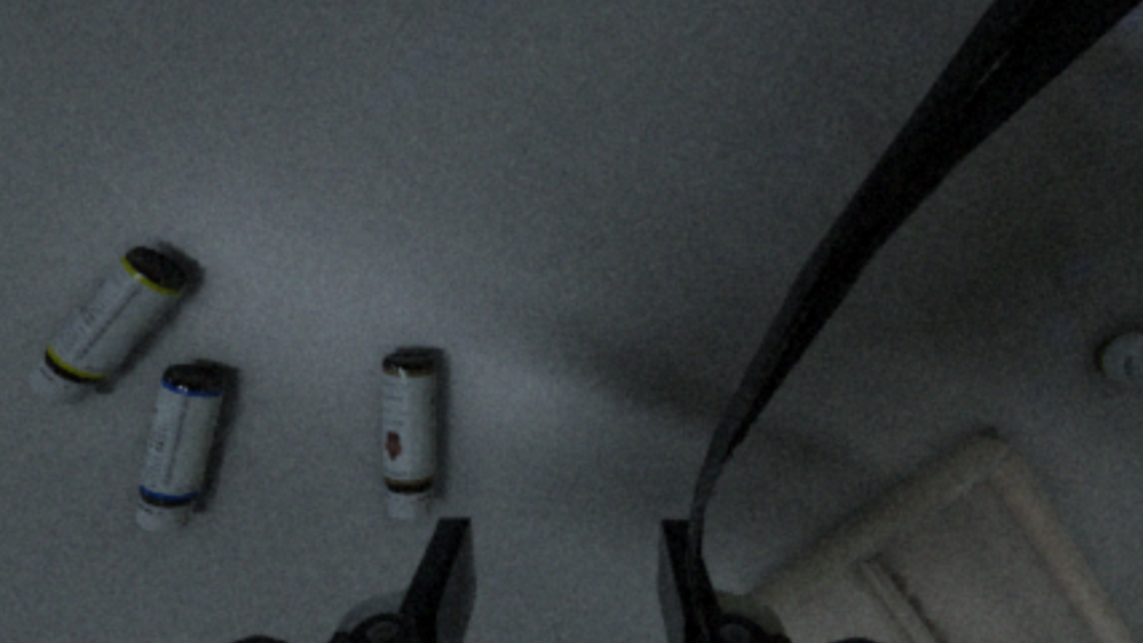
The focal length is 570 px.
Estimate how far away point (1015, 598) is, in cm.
33.5
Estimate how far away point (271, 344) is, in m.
0.271
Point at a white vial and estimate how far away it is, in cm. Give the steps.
Position in the image: (416, 411)
Opposite edges: (409, 354), (409, 492)
Size in pixels = 492 - 354 = 138 px
Physical size: about 6.5 cm
Depth = focal length * physical size / size in pixels = 570 * 6.5 / 138 = 26.8 cm
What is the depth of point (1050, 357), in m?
0.299
